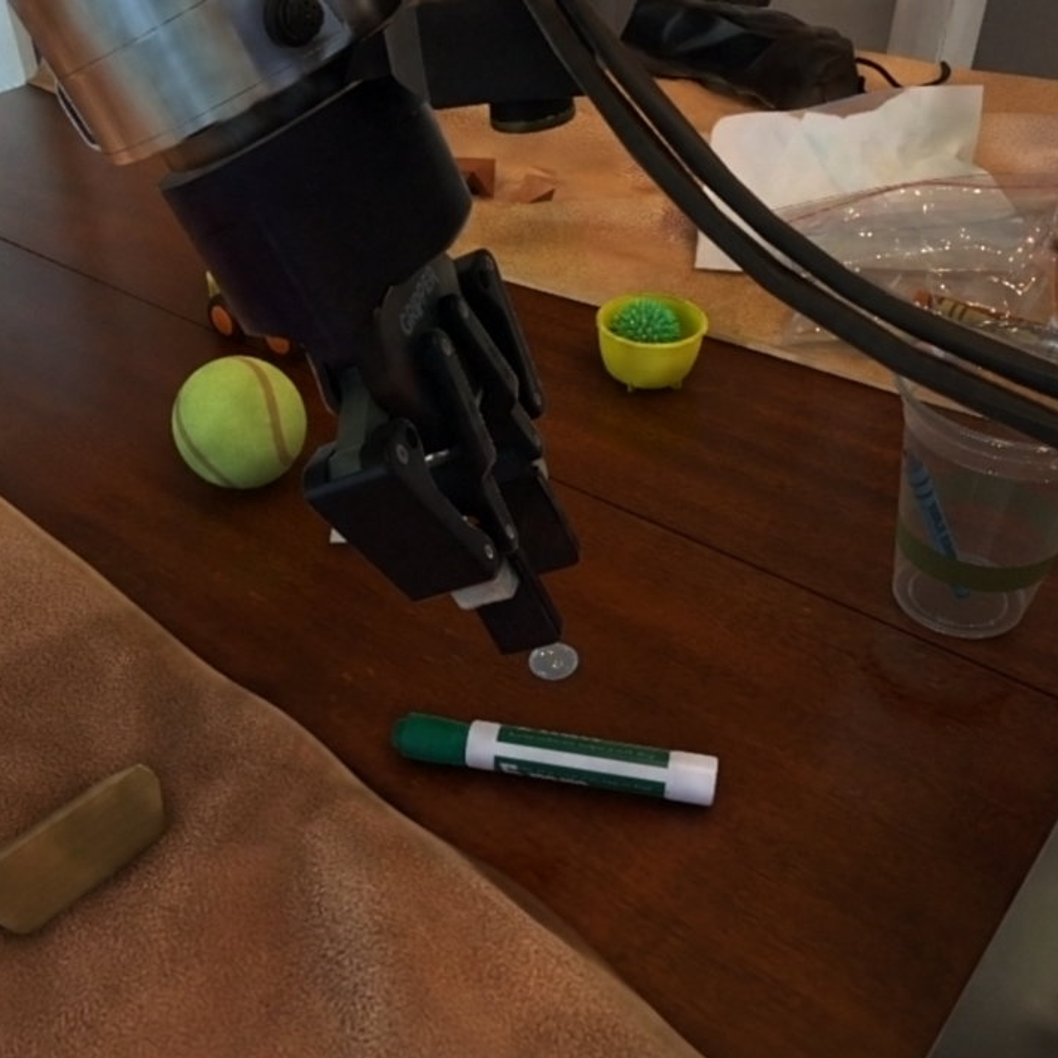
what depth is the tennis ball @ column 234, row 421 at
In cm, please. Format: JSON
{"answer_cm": 56.4}
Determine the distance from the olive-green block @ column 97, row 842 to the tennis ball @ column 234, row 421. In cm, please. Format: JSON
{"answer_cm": 21.8}
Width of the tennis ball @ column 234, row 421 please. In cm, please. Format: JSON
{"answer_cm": 6.3}
